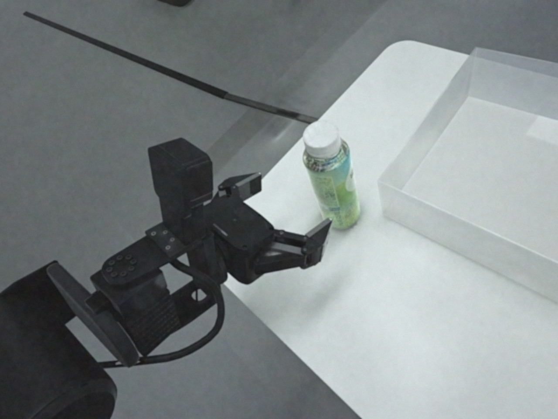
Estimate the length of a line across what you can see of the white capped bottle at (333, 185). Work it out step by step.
Physical span ≈ 5.4 cm
Edge pixels: (313, 191), (354, 179)
Span in pixels = √((354 - 313)² + (191 - 179)²) = 43 px
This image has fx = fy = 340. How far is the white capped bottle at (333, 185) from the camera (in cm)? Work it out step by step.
Depth = focal length · physical span / span in pixels = 340 · 5.4 / 43 = 42.7 cm
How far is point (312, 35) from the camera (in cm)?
204.7
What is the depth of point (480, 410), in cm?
36.3
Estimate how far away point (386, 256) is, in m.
0.472
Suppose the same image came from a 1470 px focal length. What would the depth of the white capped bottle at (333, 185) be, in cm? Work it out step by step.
Depth = focal length · physical span / span in pixels = 1470 · 5.4 / 43 = 184.6 cm
